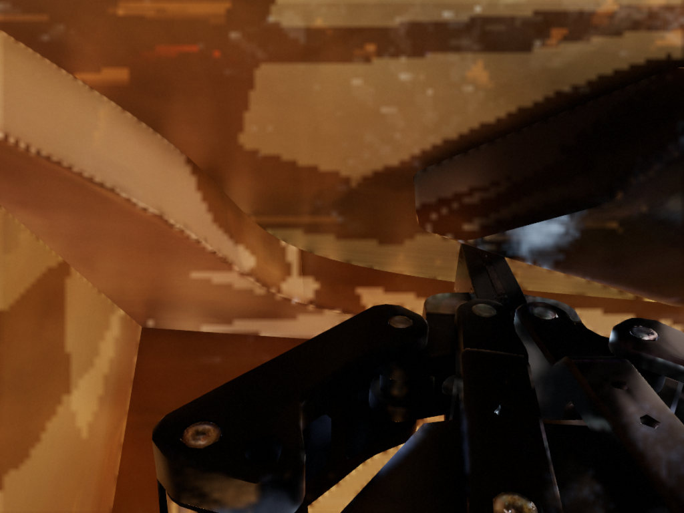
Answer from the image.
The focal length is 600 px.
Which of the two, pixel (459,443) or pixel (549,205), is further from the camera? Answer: pixel (549,205)
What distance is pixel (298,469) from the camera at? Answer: about 8.3cm
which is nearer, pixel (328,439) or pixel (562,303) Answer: pixel (328,439)
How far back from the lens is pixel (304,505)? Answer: about 8.8cm
